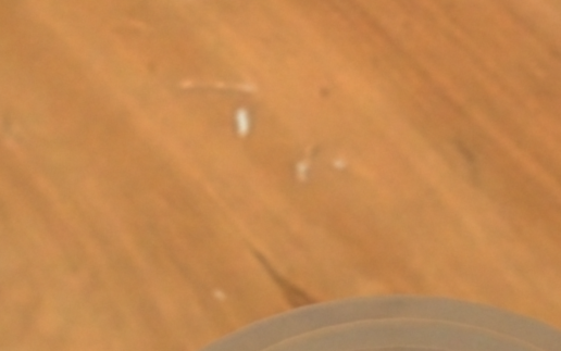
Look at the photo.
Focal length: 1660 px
> From where this photo was taken, how far away is the spot at (438, 235)?
About 0.212 m.
> What's the z-distance of the spot at (142, 124) from the camera?
About 0.223 m.
> Distance between the spot at (89, 312) and the spot at (206, 335) please
About 0.015 m.
> I'd like the distance from the camera to the spot at (39, 182).
About 0.220 m.
